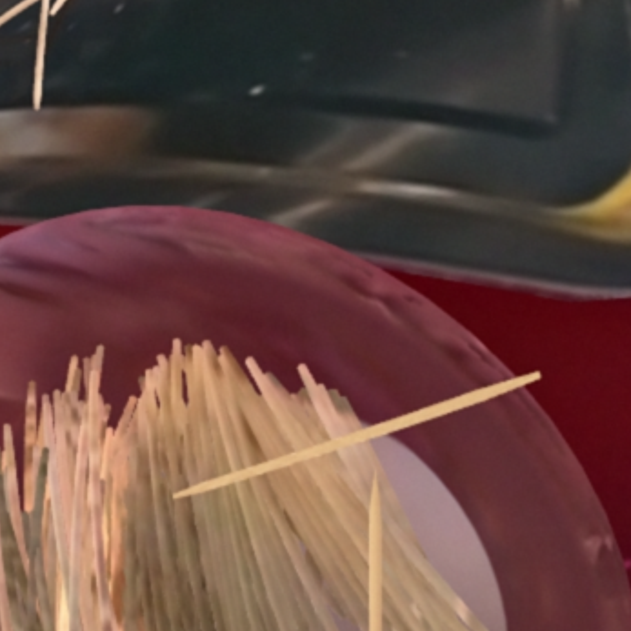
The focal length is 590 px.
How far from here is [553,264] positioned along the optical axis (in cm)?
9.2

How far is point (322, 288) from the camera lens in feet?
0.254

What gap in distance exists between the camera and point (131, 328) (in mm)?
102

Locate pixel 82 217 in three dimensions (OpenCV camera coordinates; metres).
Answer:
(-0.034, -0.014, 0.080)

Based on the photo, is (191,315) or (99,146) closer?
(191,315)

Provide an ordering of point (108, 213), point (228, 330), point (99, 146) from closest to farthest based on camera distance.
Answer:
point (108, 213), point (228, 330), point (99, 146)

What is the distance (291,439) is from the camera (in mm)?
95

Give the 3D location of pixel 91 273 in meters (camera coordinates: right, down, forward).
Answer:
(-0.035, -0.007, 0.088)

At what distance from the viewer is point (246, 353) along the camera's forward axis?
0.105 meters

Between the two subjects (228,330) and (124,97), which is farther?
(124,97)

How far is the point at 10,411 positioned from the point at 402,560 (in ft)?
0.268

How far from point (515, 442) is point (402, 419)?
1.5 cm

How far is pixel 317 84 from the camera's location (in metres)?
0.116

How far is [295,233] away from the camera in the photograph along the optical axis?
7.5 cm

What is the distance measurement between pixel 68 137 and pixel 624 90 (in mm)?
123

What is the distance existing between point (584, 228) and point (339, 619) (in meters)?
0.084

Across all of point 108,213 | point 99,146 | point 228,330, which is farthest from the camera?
point 99,146

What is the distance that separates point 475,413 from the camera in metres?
0.075

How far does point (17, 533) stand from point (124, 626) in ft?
0.087

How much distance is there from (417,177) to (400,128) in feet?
0.037

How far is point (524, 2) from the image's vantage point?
115 mm

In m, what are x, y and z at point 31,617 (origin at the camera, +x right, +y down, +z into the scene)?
(-0.054, 0.053, 0.089)

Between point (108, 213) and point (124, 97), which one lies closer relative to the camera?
point (108, 213)
